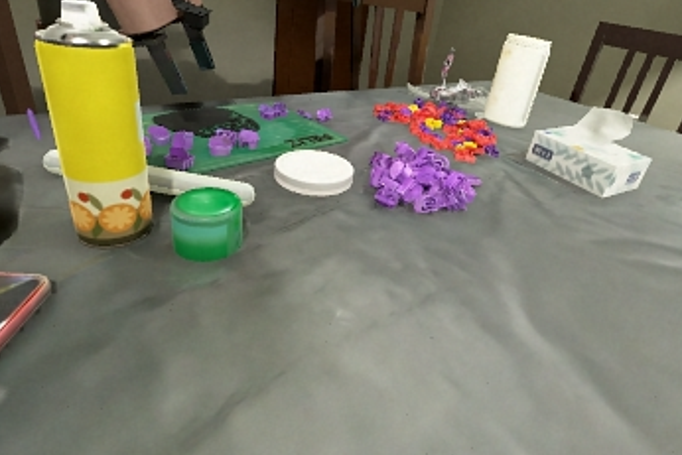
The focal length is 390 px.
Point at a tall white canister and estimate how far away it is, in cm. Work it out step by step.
Pixel: (509, 107)
Edge pixels: (503, 125), (530, 37)
Size in the image = sqrt((530 - 503)**2 + (125 - 37)**2) = 92 px
True size ~ 19.2 cm
Depth = focal length * true size / size in the image = 390 * 19.2 / 92 = 81.4 cm
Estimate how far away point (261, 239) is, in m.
0.376
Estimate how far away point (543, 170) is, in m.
0.678
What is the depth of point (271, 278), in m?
0.330
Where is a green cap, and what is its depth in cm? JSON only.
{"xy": [200, 237], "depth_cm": 32.4}
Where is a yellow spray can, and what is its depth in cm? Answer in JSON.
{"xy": [81, 65], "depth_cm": 26.2}
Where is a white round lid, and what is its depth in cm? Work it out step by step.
Pixel: (330, 170)
Edge pixels: (274, 172), (352, 172)
Size in the image = 352 - 274 = 78 px
True size ~ 9.8 cm
Depth = focal length * true size / size in the image = 390 * 9.8 / 78 = 49.0 cm
